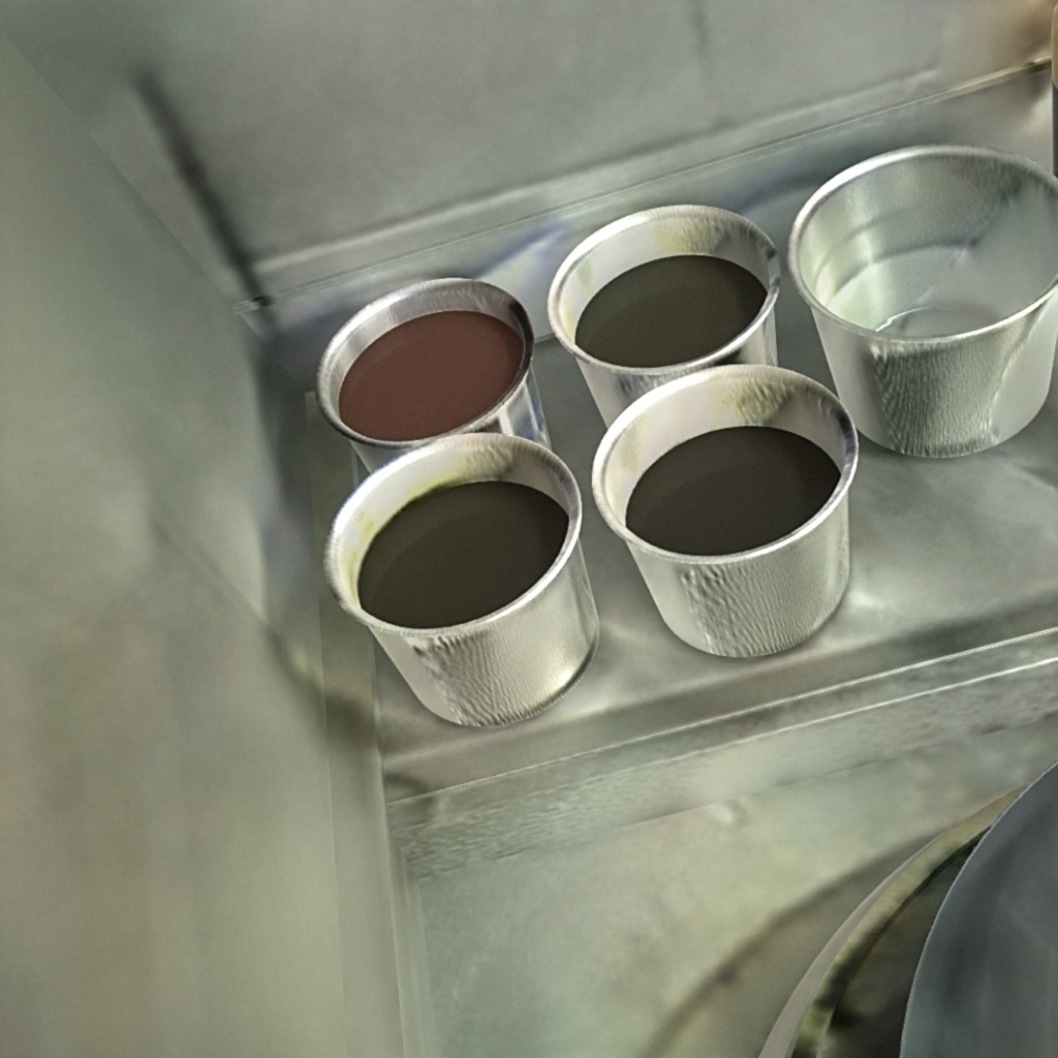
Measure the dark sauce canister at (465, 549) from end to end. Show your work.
Physical size ≈ 18.1 cm
Opposite edges: (390, 460), (577, 683)
Apparent size = √((577 − 390)² + (683 − 460)²) = 291 px
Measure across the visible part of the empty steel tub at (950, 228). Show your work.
Physical size ≈ 20.6 cm
Opposite edges: (922, 144), (922, 456)
Apparent size = 456 − 144 = 312 px
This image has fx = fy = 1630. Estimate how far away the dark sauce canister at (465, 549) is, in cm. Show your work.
Depth = focal length × physical size / apparent size = 1630 × 18.1 / 291 = 101.4 cm
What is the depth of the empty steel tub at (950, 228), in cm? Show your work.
Depth = focal length × physical size / apparent size = 1630 × 20.6 / 312 = 107.6 cm
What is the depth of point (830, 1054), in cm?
78.7
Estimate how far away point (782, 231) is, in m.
1.195
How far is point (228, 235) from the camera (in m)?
1.125
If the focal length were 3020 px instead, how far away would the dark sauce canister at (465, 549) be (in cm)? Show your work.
Depth = focal length × physical size / apparent size = 3020 × 18.1 / 291 = 187.8 cm
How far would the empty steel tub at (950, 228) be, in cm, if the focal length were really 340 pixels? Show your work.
Depth = focal length × physical size / apparent size = 340 × 20.6 / 312 = 22.4 cm
